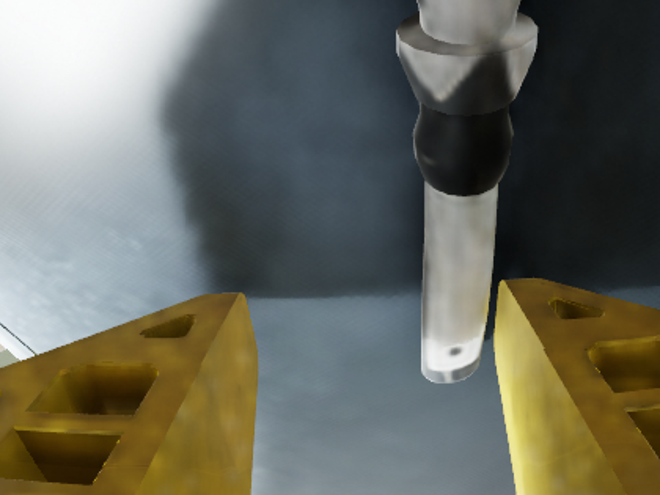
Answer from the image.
the spot at pixel 203,106 vs the spot at pixel 377,428, which is further away
Answer: the spot at pixel 377,428
What's the camera's distance to the spot at pixel 123,84 (centimetres)?
Answer: 8.4 cm
Is the camera more than 20 cm away from the spot at pixel 555,74?
Answer: nope
Let me know the depth of the spot at pixel 168,205. (Unit: centimetres)
Answer: 9.6 cm
Estimate depth: the spot at pixel 354,216. (Unit: centimetres)
Answer: 9.5 cm
